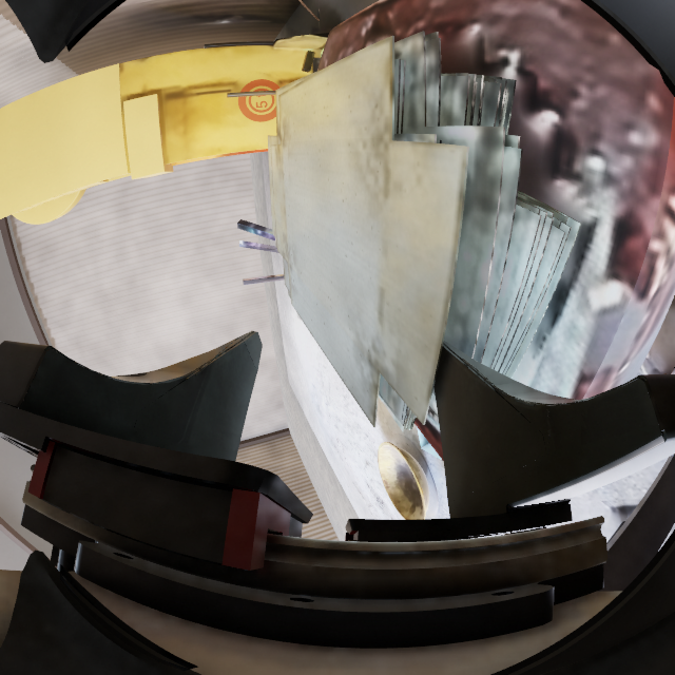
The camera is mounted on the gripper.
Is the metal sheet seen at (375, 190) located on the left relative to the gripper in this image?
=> No.
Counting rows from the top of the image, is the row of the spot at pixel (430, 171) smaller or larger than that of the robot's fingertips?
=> Smaller.
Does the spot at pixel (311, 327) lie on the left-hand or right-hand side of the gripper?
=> Left.
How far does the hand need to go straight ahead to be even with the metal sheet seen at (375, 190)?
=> 4.9cm.
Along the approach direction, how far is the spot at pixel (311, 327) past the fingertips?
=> 9.0cm.
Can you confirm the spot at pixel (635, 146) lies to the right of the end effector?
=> Yes.
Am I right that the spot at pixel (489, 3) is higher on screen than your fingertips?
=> Yes.
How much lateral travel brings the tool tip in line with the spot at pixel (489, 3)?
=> Right: 6.1cm.
